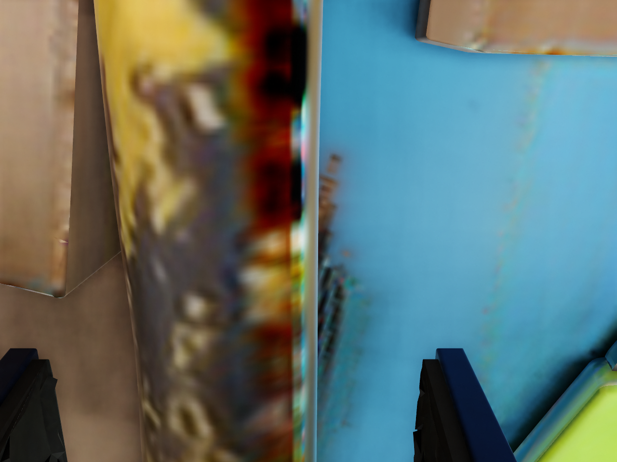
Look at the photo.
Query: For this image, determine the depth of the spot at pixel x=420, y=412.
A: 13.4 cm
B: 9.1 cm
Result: B: 9.1 cm
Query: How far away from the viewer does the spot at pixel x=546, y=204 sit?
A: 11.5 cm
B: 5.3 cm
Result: A: 11.5 cm
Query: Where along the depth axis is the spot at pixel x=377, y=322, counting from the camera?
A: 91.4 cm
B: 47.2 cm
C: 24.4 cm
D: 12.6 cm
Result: D: 12.6 cm
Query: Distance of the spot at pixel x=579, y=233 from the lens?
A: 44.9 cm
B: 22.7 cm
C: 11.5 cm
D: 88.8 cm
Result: C: 11.5 cm
